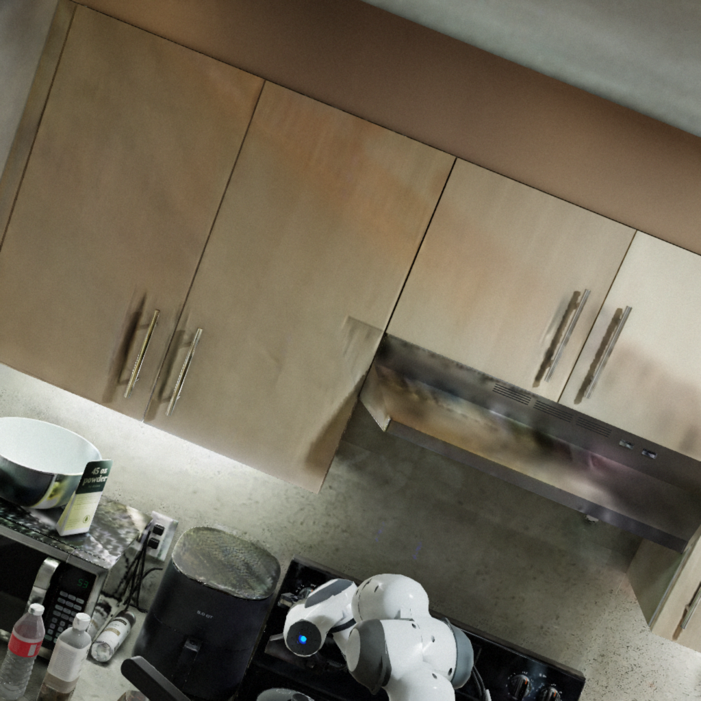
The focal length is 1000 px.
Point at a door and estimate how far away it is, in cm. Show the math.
Pixel: (483, 276)
Endpoints: (421, 244), (596, 316)
Apparent size = √((596 - 421)² + (316 - 244)²) = 189 px
Physical size ≈ 38.2 cm
Depth = focal length × physical size / apparent size = 1000 × 38.2 / 189 = 202.1 cm
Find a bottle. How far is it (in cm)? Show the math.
Pixel: (65, 649)
Endpoints: (50, 662), (80, 672)
Apparent size = √((80 - 50)² + (672 - 662)²) = 32 px
Physical size ≈ 6.8 cm
Depth = focal length × physical size / apparent size = 1000 × 6.8 / 32 = 212.5 cm
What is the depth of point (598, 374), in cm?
200.0
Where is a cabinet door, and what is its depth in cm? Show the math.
Pixel: (298, 326)
Endpoints: (224, 455), (361, 118)
Apparent size = √((361 - 224)² + (455 - 118)²) = 364 px
Physical size ≈ 76.4 cm
Depth = focal length × physical size / apparent size = 1000 × 76.4 / 364 = 209.9 cm
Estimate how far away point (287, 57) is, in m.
1.986
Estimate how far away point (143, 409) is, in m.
2.147
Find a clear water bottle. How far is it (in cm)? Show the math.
Pixel: (29, 639)
Endpoints: (6, 651), (34, 660)
Apparent size = √((34 - 6)² + (660 - 651)²) = 29 px
Physical size ≈ 5.8 cm
Depth = focal length × physical size / apparent size = 1000 × 5.8 / 29 = 200.0 cm
